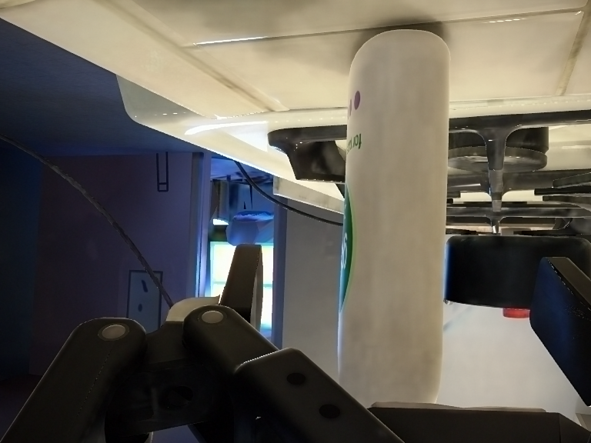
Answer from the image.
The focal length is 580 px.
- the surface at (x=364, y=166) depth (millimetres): 152
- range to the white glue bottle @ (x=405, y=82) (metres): 0.147
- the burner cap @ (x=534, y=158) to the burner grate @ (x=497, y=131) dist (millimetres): 106
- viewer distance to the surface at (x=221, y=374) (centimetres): 10.3
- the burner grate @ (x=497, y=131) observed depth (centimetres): 27.1
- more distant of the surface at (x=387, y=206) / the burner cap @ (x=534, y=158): burner cap @ (x=534, y=158)
